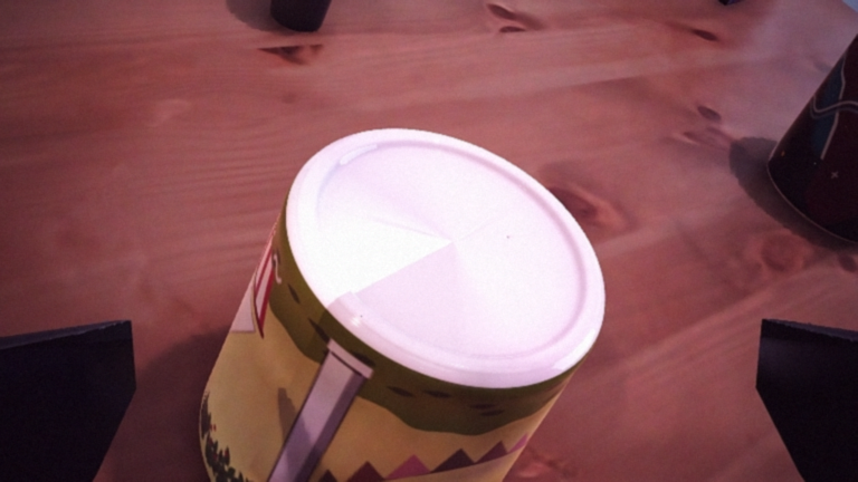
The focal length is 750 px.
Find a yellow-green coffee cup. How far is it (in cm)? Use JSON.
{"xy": [403, 292], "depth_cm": 14.2}
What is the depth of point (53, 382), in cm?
8.4
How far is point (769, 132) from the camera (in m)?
0.429
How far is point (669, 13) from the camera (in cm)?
50.0
